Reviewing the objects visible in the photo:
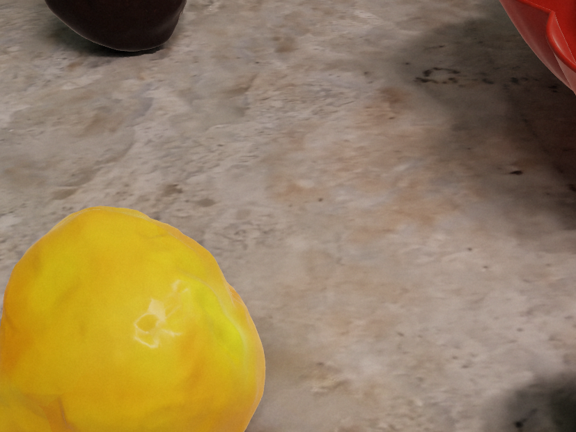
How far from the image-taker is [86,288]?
158mm

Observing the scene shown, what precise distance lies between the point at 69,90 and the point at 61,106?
0.040 feet

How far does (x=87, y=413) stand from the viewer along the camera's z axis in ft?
0.506

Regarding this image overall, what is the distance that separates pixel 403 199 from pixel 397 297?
48mm

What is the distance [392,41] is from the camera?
0.373 m

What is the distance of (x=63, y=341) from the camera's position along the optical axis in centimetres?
15.6

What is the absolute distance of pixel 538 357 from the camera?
0.220 m

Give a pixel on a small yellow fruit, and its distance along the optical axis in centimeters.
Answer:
(152, 320), 15.5 centimeters

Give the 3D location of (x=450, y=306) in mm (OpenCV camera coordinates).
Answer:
(45, 25, 235)

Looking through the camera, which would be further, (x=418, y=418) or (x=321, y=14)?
(x=321, y=14)

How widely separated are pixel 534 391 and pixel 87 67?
0.222 metres

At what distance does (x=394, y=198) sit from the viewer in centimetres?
27.6

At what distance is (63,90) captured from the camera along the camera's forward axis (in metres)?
0.329

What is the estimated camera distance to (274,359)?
0.710 feet

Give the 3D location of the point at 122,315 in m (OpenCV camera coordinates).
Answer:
(-0.030, 0.018, 0.155)

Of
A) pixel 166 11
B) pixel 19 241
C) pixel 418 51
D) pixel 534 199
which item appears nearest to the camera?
pixel 19 241

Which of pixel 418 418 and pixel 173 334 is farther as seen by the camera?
pixel 418 418

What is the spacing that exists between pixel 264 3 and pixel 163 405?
0.932 ft
